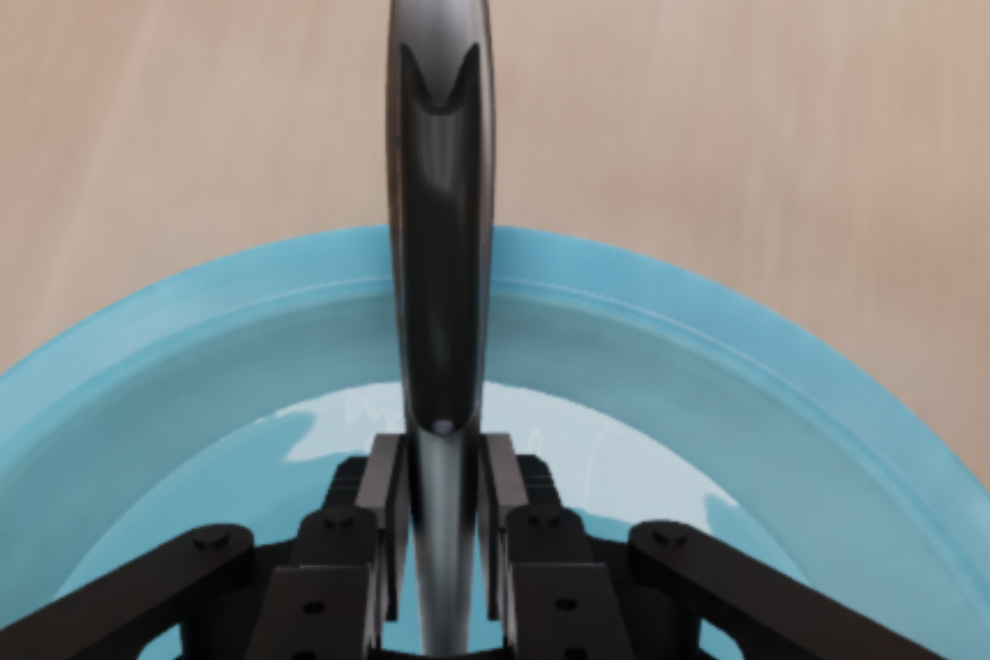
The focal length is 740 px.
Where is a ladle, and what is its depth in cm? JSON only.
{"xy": [421, 208], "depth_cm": 13.0}
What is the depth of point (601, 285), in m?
0.158
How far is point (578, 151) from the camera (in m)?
0.267
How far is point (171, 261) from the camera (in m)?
0.254
